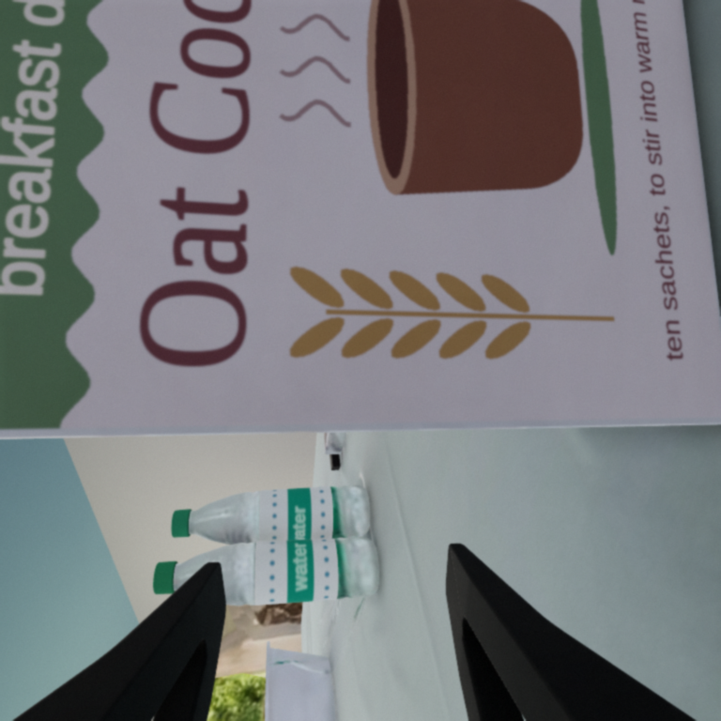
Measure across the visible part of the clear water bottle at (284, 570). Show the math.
Physical size ≈ 21.1 cm
Edge pixels: (173, 579), (379, 564)
Size in pixels = √((379 − 173)² + (579 − 564)²) = 207 px
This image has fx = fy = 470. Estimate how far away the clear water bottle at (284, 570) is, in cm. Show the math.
Depth = focal length × physical size / size in pixels = 470 × 21.1 / 207 = 47.9 cm
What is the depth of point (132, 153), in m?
0.100
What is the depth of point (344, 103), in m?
0.110
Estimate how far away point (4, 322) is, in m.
0.091
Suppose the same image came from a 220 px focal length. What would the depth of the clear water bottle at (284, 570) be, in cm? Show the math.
Depth = focal length × physical size / size in pixels = 220 × 21.1 / 207 = 22.4 cm
